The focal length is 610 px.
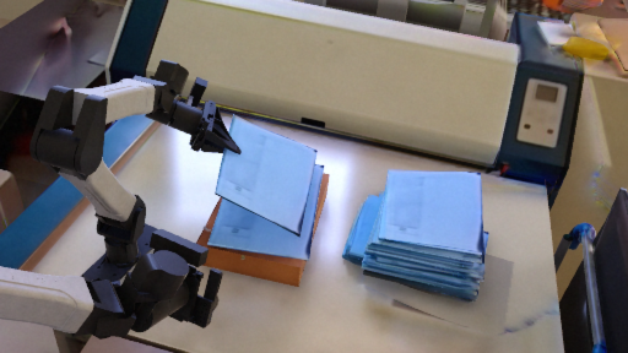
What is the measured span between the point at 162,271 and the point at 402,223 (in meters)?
0.567

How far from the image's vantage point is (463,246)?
3.943 ft

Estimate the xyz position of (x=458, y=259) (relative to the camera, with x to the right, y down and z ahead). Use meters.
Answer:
(0.281, 0.161, 1.187)

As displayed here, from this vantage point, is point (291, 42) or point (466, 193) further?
point (291, 42)

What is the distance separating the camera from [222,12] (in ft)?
5.785

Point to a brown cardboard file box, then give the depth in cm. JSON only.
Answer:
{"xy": [237, 262], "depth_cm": 123.6}

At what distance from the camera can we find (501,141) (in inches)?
63.49

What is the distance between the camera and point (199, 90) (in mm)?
1310

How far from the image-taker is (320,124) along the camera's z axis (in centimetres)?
170.1

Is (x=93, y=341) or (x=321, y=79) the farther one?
(x=321, y=79)

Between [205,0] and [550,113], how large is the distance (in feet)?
3.336

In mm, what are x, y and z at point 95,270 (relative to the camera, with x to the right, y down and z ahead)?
(-439, 188, 1221)

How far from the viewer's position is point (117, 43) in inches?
69.73

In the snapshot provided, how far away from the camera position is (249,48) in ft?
5.680

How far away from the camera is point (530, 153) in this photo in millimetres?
1584

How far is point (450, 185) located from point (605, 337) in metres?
0.439

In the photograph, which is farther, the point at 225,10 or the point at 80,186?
the point at 225,10

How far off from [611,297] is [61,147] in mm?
1060

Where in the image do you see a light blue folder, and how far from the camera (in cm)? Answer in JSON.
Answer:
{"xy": [275, 175], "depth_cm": 128.4}
